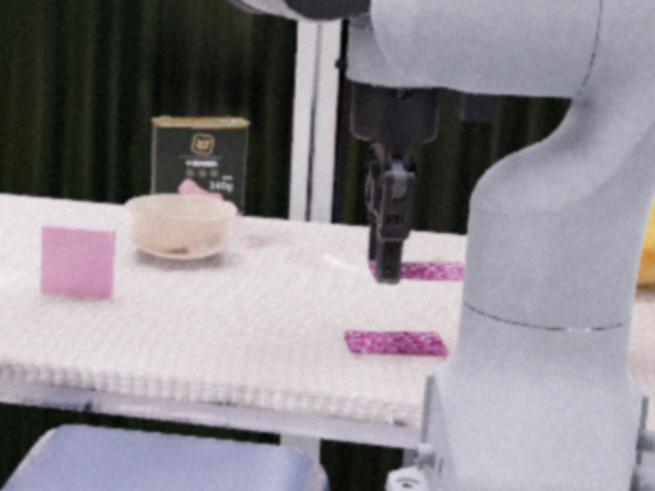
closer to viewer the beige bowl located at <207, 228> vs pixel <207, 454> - pixel <207, 454>
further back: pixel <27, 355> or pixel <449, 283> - pixel <449, 283>
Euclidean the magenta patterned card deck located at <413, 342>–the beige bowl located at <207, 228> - 0.30 m
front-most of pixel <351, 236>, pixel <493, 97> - pixel <493, 97>
